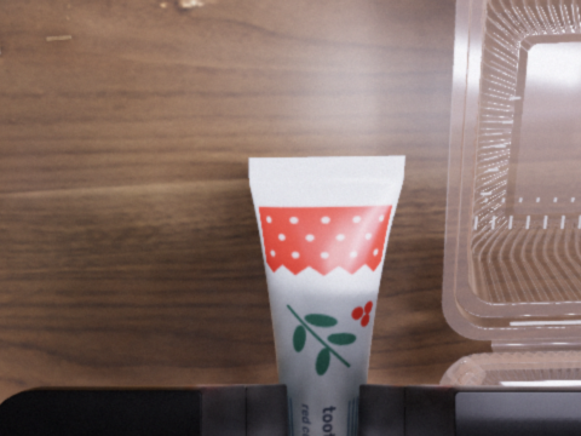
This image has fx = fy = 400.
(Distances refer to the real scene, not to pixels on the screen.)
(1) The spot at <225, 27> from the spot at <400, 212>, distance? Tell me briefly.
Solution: Looks like 109 mm.
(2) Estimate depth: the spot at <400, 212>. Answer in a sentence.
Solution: The spot at <400, 212> sits about 181 mm away.
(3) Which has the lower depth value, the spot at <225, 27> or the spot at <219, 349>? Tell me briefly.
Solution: The spot at <225, 27>, it seems.
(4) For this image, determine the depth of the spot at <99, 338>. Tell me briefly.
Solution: About 203 mm.
